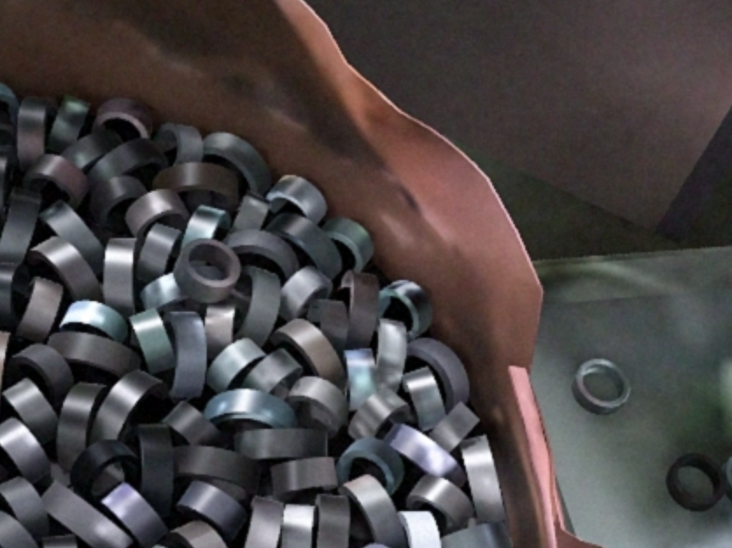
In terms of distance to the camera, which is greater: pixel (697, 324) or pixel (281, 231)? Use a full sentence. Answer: As for pixel (697, 324) and pixel (281, 231), the farther away is pixel (697, 324).
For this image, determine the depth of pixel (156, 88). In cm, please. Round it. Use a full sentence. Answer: Seen from the camera, pixel (156, 88) lies at a depth of 87 cm.
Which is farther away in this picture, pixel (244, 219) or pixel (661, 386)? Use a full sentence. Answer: As for pixel (244, 219) and pixel (661, 386), the farther away is pixel (661, 386).
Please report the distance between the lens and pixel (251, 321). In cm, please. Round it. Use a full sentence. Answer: Pixel (251, 321) appears at a camera distance of 80 cm.
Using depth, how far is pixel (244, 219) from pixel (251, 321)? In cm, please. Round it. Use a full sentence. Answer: The real-world distance between pixel (244, 219) and pixel (251, 321) is approximately 7 cm.
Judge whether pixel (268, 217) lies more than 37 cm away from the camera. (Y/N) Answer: Y
